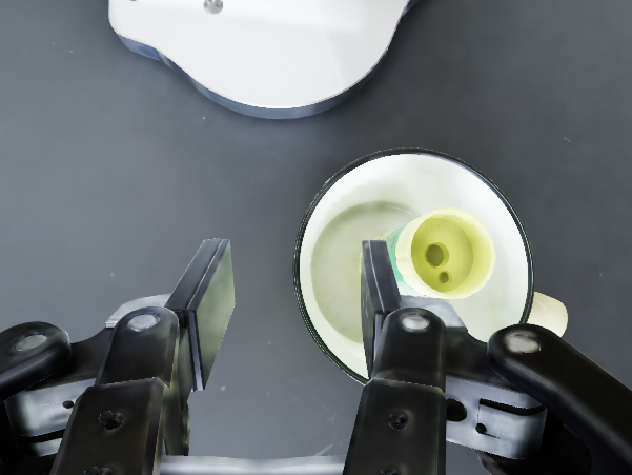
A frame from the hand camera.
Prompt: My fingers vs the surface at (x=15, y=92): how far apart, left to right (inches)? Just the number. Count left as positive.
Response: +7

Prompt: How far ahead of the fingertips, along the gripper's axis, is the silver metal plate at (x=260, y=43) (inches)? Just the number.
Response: 6

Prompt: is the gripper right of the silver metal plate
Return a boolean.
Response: True

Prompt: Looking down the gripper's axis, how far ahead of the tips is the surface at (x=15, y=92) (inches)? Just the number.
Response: 6

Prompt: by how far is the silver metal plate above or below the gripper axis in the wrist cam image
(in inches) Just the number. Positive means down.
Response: -2

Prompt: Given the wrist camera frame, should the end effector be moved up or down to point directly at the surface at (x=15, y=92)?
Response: up

